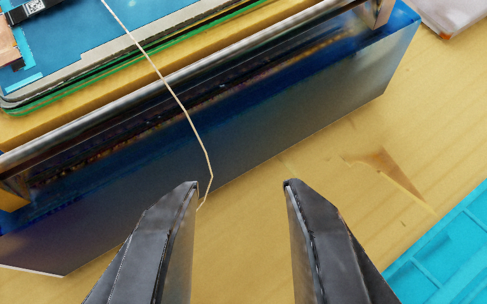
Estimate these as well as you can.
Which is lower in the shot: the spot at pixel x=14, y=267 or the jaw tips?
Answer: the spot at pixel x=14, y=267
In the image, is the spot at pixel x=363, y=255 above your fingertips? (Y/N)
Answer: N
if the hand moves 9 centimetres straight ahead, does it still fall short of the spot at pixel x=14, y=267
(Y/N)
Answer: N
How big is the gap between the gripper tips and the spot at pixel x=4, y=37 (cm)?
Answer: 14.2 centimetres
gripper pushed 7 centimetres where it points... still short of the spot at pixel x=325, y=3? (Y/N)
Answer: Y
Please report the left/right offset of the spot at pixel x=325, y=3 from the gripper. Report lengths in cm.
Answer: 4.1 centimetres to the right
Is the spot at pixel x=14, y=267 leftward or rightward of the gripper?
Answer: left
